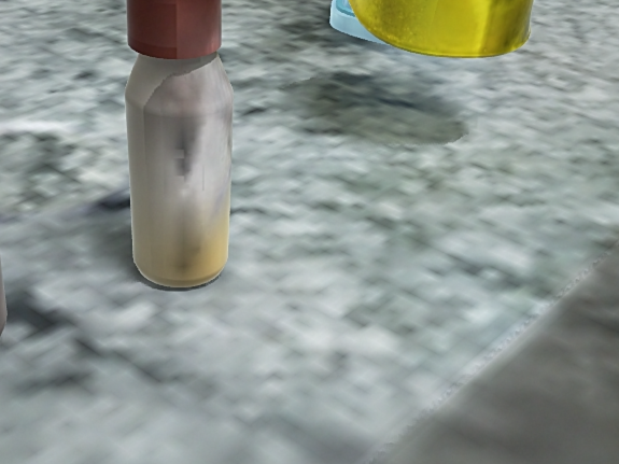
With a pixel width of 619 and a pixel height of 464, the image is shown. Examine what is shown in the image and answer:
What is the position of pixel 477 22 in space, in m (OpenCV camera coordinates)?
(0.086, -0.107, 0.503)

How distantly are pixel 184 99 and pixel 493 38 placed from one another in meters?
0.202

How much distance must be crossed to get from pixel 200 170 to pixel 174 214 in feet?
0.074

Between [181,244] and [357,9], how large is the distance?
18.6cm

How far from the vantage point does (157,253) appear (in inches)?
16.35

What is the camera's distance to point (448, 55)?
0.511 m

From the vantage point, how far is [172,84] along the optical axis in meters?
0.378

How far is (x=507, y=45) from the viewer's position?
1.708 feet

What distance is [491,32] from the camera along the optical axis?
51.0 centimetres

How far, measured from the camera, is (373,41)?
2.284ft

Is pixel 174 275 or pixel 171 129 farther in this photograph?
pixel 174 275

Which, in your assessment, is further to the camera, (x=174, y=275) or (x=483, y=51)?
(x=483, y=51)

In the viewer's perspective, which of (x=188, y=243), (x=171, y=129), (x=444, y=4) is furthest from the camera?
(x=444, y=4)

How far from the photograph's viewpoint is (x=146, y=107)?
0.382 metres

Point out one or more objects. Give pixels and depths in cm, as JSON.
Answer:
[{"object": "red capped bottle", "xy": [168, 126], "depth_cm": 38.3}]

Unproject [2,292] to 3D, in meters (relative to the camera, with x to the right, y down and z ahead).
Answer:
(-0.120, 0.024, 0.382)

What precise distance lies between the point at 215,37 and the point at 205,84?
0.061ft

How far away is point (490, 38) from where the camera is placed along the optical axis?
512 millimetres
